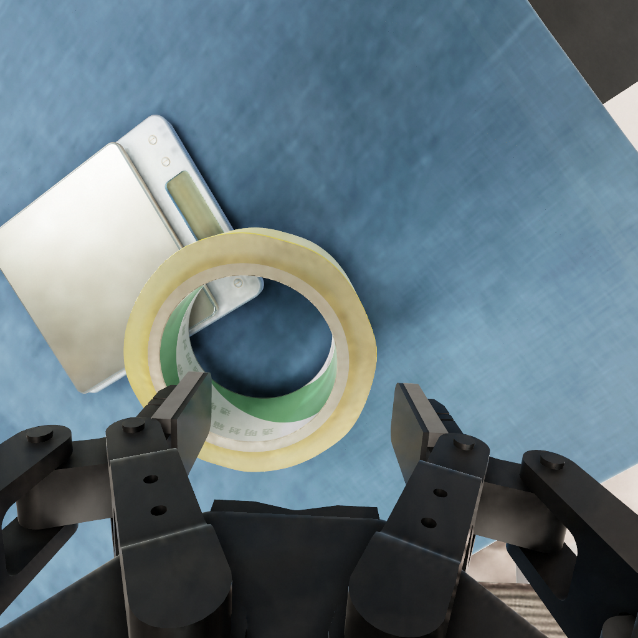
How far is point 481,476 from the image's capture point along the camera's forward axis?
0.09m

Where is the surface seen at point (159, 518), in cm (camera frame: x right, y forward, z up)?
(-2.4, 6.8, -3.1)

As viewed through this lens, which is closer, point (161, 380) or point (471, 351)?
point (161, 380)

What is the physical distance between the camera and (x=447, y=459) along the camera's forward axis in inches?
3.93

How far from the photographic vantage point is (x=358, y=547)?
73 mm

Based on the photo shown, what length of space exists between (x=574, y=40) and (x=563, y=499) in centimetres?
43.8

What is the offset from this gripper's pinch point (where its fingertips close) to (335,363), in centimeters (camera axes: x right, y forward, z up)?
(1.3, 4.7, 1.0)

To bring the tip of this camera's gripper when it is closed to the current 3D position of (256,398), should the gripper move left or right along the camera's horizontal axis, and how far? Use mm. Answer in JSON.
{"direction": "left", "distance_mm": 28}

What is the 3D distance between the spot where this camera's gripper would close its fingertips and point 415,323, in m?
0.10

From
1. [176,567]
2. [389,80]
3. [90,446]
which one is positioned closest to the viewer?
[176,567]

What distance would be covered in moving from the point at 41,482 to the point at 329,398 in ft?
0.38

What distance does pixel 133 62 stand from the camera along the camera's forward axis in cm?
22.8

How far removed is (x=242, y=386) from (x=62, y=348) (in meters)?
0.10

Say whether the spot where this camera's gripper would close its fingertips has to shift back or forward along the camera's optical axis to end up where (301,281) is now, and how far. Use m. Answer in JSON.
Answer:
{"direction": "forward", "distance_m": 0.027}

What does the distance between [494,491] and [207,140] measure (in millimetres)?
206

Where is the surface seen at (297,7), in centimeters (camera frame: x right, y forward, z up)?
(-1.0, 21.1, 14.7)

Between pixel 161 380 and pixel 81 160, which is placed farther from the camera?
pixel 81 160

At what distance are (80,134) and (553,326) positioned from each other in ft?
0.86

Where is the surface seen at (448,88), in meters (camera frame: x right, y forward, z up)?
(0.060, 0.206, 0.106)

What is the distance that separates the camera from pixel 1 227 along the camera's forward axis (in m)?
0.24

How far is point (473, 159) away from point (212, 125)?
130 millimetres

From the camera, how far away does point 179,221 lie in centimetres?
22.9

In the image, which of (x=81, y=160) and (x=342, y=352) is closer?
(x=342, y=352)

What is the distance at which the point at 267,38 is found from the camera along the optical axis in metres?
0.21

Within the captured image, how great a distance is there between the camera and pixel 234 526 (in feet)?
0.25

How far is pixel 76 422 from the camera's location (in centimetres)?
27.2

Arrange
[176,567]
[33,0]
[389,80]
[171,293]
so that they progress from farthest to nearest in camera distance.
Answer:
[33,0]
[389,80]
[171,293]
[176,567]
